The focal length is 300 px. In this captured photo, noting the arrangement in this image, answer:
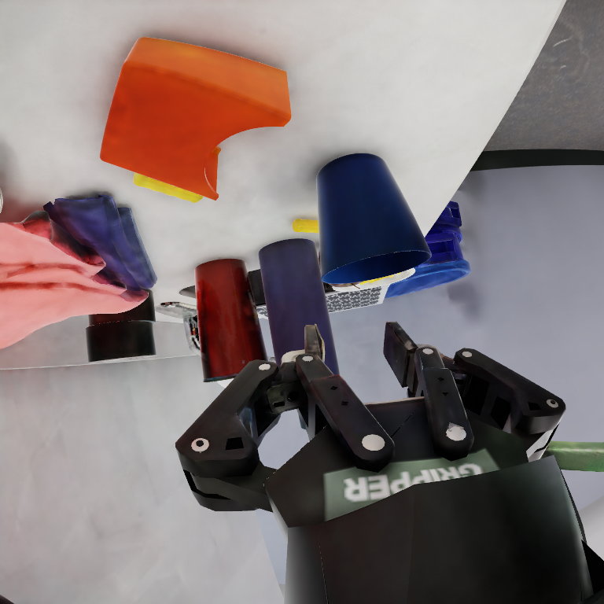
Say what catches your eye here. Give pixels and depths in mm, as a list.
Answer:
- blue cup (348, 214): 180 mm
- dark red tumbler (224, 351): 336 mm
- pink cloth (37, 250): 154 mm

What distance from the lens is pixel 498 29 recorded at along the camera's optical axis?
0.08 meters

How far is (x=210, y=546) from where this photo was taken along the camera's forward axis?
0.66 meters

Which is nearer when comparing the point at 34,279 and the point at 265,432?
the point at 265,432

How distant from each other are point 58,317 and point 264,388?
29.2 centimetres

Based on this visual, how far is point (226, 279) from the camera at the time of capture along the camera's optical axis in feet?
1.17

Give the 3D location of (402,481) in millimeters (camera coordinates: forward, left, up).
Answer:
(65, -26, -46)

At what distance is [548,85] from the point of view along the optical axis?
0.90 m

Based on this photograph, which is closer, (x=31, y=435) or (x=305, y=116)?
(x=305, y=116)

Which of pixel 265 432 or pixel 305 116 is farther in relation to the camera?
pixel 305 116

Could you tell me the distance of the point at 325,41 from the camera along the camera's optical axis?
0.315 feet

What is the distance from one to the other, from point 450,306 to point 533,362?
2.215 ft

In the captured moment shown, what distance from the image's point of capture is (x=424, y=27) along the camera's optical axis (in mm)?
87

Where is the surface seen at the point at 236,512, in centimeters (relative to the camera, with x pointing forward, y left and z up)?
(87.8, 23.4, -74.9)

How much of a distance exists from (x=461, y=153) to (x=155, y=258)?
323 millimetres

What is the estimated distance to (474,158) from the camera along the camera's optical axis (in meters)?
0.21

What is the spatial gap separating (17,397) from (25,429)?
0.167ft

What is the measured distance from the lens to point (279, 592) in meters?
0.93
